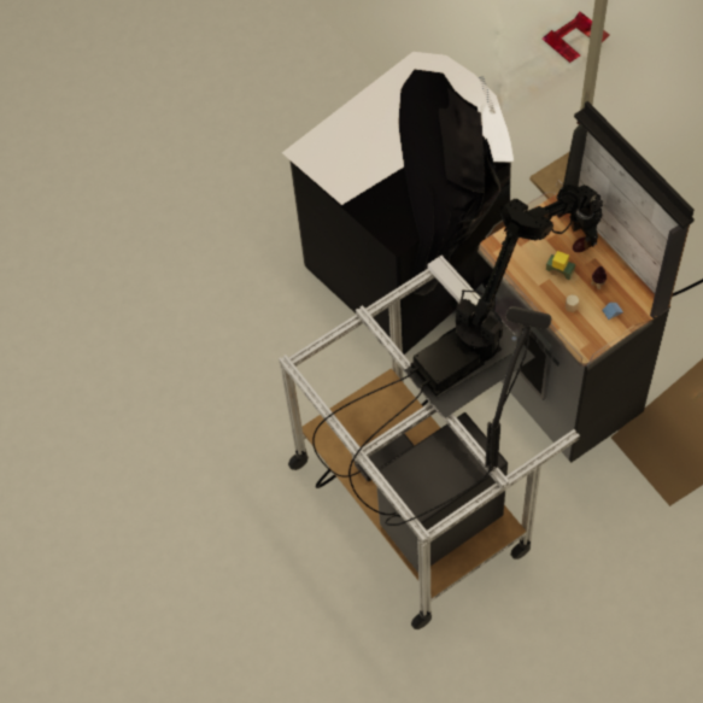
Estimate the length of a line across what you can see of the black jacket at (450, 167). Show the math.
Physical size ≈ 45.6 cm
Edge pixels: (441, 72), (458, 249)
Size in pixels = sqrt((458 - 441)^2 + (249 - 72)^2) = 178 px
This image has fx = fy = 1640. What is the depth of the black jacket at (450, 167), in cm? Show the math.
Depth = focal length * physical size / size in pixels = 1640 * 45.6 / 178 = 420.1 cm
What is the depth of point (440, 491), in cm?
357.3
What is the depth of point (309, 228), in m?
4.174
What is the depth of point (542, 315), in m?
3.264
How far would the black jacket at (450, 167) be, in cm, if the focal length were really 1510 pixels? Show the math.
Depth = focal length * physical size / size in pixels = 1510 * 45.6 / 178 = 386.8 cm
